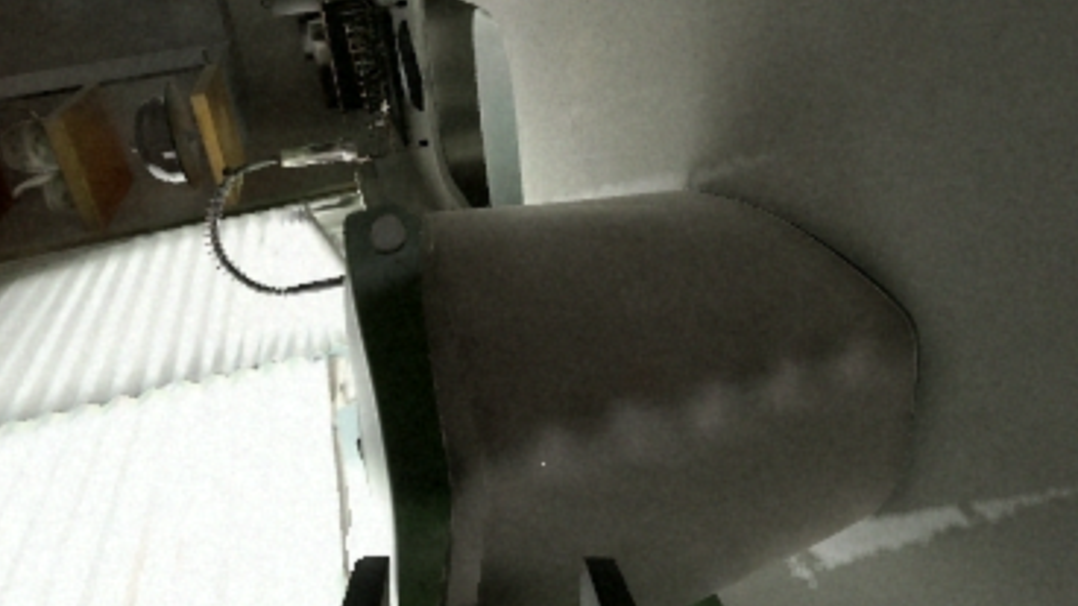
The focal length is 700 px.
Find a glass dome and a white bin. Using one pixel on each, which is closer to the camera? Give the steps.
Glass dome: pixel (153, 106), depth ≈ 185.4 cm
White bin: pixel (502, 390), depth ≈ 23.8 cm
Depths: 23.8 < 185.4
Closer to the camera: white bin
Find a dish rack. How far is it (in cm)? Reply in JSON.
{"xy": [344, 39], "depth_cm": 179.1}
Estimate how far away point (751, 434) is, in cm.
25.3
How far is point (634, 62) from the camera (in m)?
0.480
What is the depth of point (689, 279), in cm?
29.2
